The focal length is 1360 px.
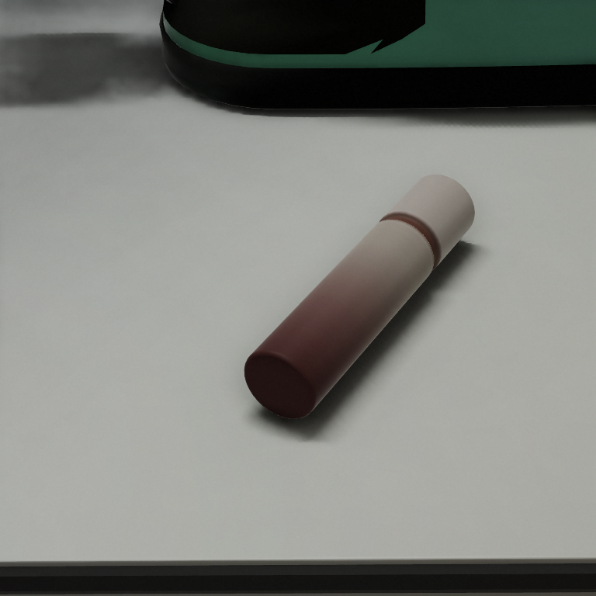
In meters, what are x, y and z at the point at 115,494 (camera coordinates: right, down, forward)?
(-0.041, 0.045, 0.307)

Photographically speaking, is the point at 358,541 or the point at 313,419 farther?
the point at 313,419

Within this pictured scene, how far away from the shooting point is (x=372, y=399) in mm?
328

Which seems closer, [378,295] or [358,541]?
[358,541]

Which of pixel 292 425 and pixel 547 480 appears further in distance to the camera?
pixel 292 425

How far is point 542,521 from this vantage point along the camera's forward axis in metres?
0.291

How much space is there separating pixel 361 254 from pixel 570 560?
0.320ft

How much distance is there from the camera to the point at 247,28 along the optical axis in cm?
44.3

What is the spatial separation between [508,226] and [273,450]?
0.359 ft

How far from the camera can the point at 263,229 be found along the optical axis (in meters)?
0.391

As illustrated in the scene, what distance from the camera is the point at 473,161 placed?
41.4cm

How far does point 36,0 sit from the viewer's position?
0.535 meters

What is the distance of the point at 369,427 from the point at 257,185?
0.378ft

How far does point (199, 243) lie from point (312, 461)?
98 millimetres

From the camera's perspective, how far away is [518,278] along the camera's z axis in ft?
1.191

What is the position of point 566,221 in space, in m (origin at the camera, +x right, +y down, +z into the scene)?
(0.076, -0.022, 0.384)

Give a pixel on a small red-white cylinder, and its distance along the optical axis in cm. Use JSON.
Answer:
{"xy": [284, 385], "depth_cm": 31.6}

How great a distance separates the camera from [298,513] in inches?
11.76
